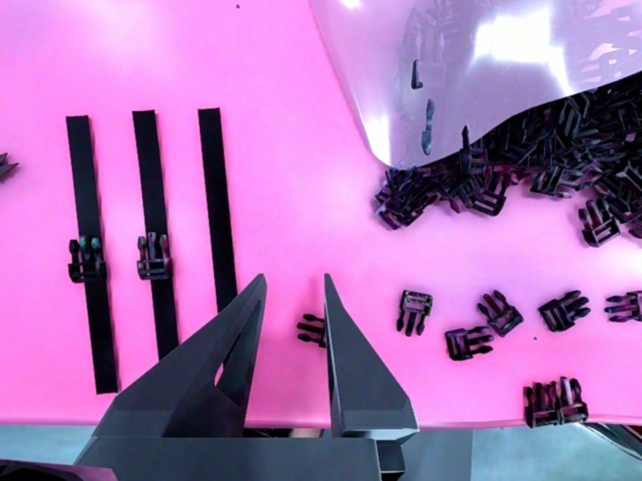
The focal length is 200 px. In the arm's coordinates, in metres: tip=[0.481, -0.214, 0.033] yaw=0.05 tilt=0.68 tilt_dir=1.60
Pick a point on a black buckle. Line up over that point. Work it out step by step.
Black buckle: at (637, 90)
Going straight down, the gripper lands at: (299, 269)
Offset right in the image ≈ 0.224 m
Offset up in the image ≈ 0.123 m
Image right, in the arm's axes = (cos(yaw), sin(yaw)) = (cos(0.05), sin(0.05)) = (0.999, 0.050)
Image up, in the arm's axes = (-sin(yaw), cos(yaw)) = (-0.050, 0.999)
Move = offset right · image right + offset up · image up = 0.224 · (0.999, 0.050) + 0.123 · (-0.050, 0.999) = (0.218, 0.134) m
Goal = tip + move = (0.481, -0.214) + (0.218, 0.134) = (0.699, -0.080) m
Length of the move = √(0.218² + 0.134²) = 0.256 m
Lined up before moving (within 0.02 m)? 0.256 ≥ 0.02, so no
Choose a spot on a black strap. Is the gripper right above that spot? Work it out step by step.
Black strap: at (226, 260)
Going straight down, the gripper lands at: (299, 269)
Offset right in the image ≈ -0.057 m
Offset up in the image ≈ 0.008 m
Image right, in the arm's axes = (cos(yaw), sin(yaw)) = (cos(0.05), sin(0.05)) = (0.999, 0.050)
Image up, in the arm's axes = (-sin(yaw), cos(yaw)) = (-0.050, 0.999)
Move = offset right · image right + offset up · image up = -0.057 · (0.999, 0.050) + 0.008 · (-0.050, 0.999) = (-0.057, 0.005) m
Goal = tip + move = (0.481, -0.214) + (-0.057, 0.005) = (0.424, -0.209) m
Length of the move = √((-0.057)² + 0.005²) = 0.057 m
Lined up (within 0.02 m)? 0.057 ≥ 0.02, so no
